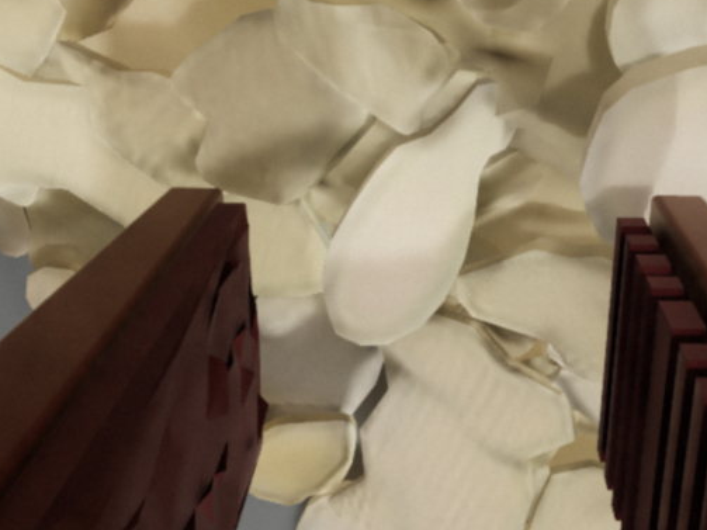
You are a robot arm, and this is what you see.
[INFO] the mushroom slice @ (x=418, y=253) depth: 12 centimeters
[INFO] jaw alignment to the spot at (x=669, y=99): right by 2 centimeters, up by 2 centimeters
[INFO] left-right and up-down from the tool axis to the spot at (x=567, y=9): right by 1 centimeter, up by 2 centimeters
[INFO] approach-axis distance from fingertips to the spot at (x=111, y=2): 7 centimeters
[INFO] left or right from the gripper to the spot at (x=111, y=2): left
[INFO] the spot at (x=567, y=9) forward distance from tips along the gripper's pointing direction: 2 centimeters
